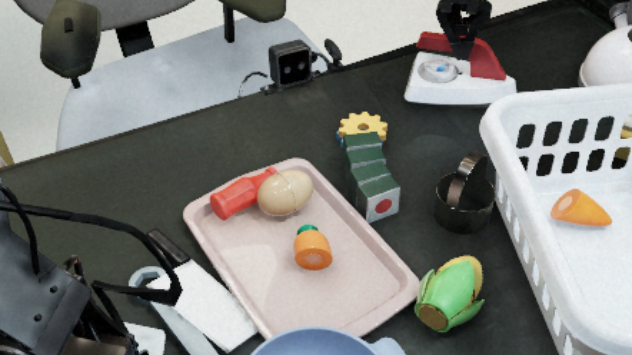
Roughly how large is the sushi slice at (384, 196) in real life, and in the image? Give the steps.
Physical span ≈ 4.5 cm
Endpoints: (357, 206), (400, 191)
Apparent span = √((400 - 357)² + (206 - 191)²) = 46 px
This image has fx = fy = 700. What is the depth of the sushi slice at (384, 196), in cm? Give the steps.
Depth = focal length · physical span / apparent span = 700 · 4.5 / 46 = 68.5 cm
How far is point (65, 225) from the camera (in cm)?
72.6
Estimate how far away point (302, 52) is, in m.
0.835
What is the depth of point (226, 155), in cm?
78.4
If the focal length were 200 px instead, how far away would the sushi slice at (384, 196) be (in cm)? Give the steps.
Depth = focal length · physical span / apparent span = 200 · 4.5 / 46 = 19.6 cm
